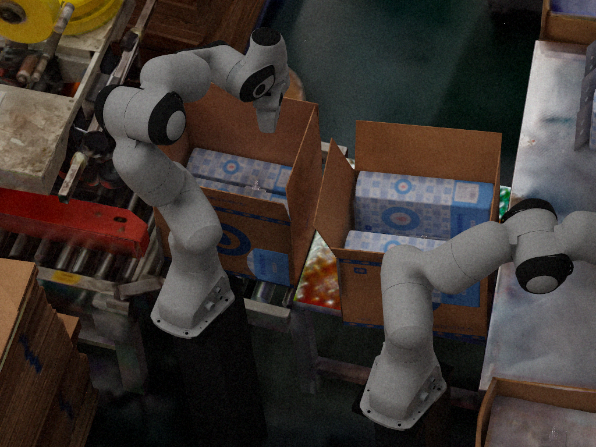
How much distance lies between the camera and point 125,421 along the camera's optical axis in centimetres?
520.3

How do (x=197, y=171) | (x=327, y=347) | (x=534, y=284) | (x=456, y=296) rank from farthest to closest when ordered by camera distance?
(x=327, y=347)
(x=197, y=171)
(x=456, y=296)
(x=534, y=284)

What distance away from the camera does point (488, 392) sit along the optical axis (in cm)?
414.9

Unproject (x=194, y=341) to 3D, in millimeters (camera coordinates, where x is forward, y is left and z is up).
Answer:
(4395, 252, -287)

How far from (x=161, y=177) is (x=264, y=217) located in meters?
0.656

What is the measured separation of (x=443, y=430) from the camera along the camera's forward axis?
176.50 inches

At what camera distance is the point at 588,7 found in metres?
4.887

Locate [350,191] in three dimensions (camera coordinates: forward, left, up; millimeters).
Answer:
(4644, -136, 82)

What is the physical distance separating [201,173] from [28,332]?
75.6cm

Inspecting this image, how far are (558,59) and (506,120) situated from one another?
907 millimetres

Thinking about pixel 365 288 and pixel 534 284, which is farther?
pixel 365 288

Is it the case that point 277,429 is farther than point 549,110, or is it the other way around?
point 277,429

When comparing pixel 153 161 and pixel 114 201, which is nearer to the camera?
pixel 153 161

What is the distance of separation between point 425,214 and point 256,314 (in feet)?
1.832

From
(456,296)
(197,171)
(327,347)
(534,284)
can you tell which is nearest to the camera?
(534,284)

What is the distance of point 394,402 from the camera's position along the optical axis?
4.171 meters

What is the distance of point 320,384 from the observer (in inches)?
205.02

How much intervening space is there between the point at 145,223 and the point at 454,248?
1.274m

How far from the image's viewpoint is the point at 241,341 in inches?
183.99

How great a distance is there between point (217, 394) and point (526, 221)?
1221 mm

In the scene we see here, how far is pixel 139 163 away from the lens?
395.1cm

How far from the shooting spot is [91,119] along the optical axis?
4.706m

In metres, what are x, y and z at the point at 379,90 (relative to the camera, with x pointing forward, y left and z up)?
(5.860, -0.266, 0.432)
